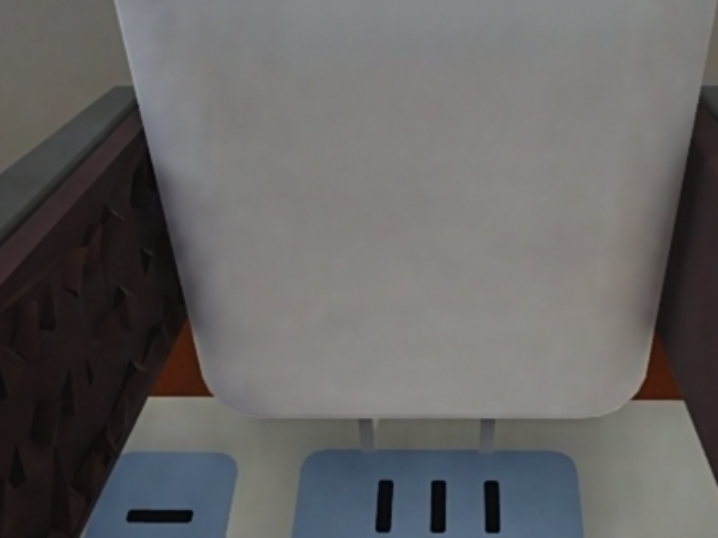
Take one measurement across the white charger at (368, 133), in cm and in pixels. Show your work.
True size ≈ 3.9 cm
Opposite edges: (146, 132), (691, 135)
Size in the image = √((691 − 146)² + (135 − 132)²) = 545 px
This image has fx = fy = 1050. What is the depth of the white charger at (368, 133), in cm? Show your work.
Distance from the camera = focal length × true size ÷ size in the image = 1050 × 3.9 ÷ 545 = 7.5 cm
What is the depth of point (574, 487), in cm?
12.6
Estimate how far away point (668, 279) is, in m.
0.09
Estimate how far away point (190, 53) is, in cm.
7.0
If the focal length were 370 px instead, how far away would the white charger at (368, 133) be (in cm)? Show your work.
Distance from the camera = focal length × true size ÷ size in the image = 370 × 3.9 ÷ 545 = 2.6 cm
